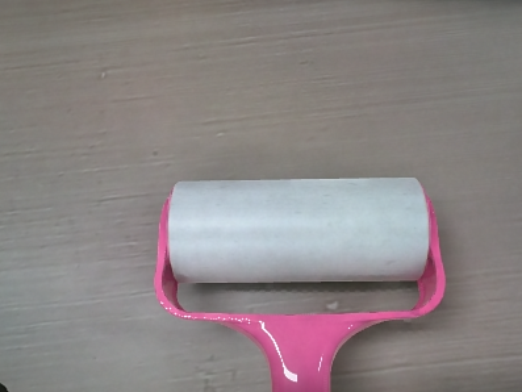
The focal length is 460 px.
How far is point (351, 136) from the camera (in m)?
0.231
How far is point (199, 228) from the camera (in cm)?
17.6
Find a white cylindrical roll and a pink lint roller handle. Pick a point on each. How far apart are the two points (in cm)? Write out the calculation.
White cylindrical roll: at (301, 232), depth ≈ 17.5 cm
Pink lint roller handle: at (303, 378), depth ≈ 15.7 cm
Offset in the image plane ≈ 4.8 cm
Depth offset = 17.5 - 15.7 = 1.8 cm
Distance = √(offset in the image plane² + depth offset²) = √(4.8² + 1.8²) = 5.1 cm
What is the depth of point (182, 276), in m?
0.185
